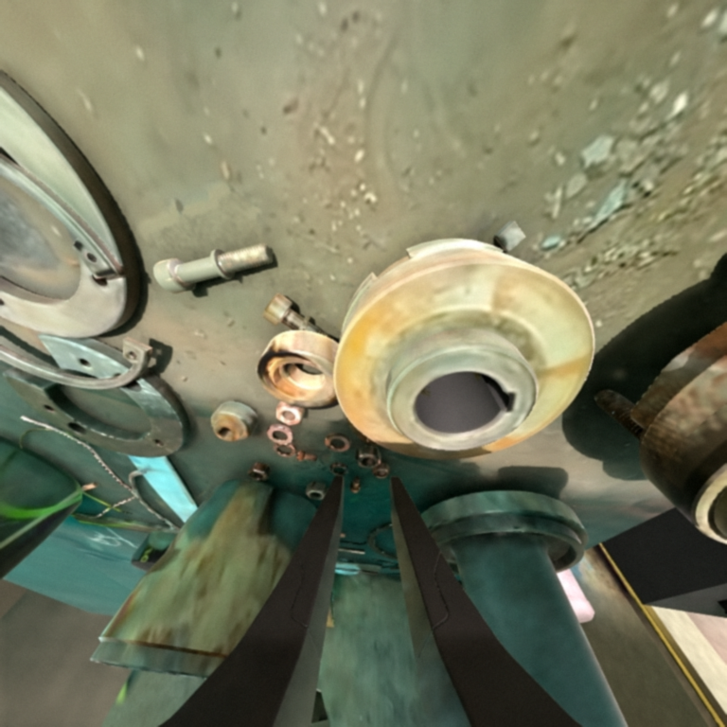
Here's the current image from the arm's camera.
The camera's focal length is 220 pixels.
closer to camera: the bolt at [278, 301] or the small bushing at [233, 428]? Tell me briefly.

It's the bolt.

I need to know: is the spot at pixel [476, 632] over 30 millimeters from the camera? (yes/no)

Yes

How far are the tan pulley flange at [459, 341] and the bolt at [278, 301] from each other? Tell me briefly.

About 56 millimeters apart.

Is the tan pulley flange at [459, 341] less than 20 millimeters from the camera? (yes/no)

No

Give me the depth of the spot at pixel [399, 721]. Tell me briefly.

Depth: 167 millimeters.

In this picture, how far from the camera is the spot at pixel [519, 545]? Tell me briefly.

Estimated at 115 millimeters.

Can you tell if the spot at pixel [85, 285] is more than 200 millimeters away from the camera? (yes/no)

No

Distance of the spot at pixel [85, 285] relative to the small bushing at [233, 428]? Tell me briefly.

About 71 millimeters apart.

